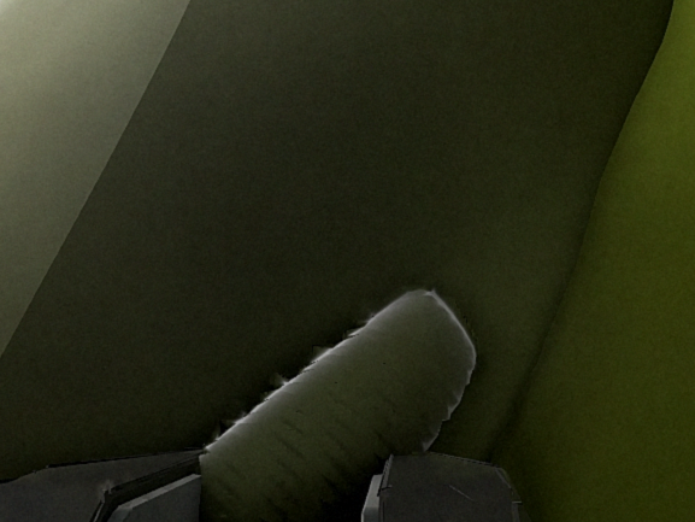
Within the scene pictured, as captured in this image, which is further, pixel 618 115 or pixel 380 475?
pixel 618 115

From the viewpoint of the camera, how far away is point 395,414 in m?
0.088

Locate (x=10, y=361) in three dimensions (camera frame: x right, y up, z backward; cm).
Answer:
(-2.5, -0.7, -9.4)

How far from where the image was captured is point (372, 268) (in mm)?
104

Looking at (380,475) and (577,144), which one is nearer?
(380,475)

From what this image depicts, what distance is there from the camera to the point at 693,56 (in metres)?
0.104

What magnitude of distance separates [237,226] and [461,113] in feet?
0.071

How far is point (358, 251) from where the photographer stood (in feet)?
0.340

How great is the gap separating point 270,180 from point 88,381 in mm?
22

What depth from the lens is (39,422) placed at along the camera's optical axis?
0.094 meters

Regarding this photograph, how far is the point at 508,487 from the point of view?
0.222 feet

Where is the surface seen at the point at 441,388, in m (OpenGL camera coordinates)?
(0.007, -0.010, -0.093)

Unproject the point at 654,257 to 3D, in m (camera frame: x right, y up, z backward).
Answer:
(0.025, 0.000, -0.100)

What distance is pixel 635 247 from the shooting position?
0.102m

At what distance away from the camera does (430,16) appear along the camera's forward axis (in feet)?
0.345

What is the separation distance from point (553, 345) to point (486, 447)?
1.0 centimetres

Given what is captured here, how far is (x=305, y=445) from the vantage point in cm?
8.6

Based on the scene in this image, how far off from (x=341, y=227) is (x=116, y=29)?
2.4 centimetres

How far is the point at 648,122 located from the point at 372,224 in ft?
0.083
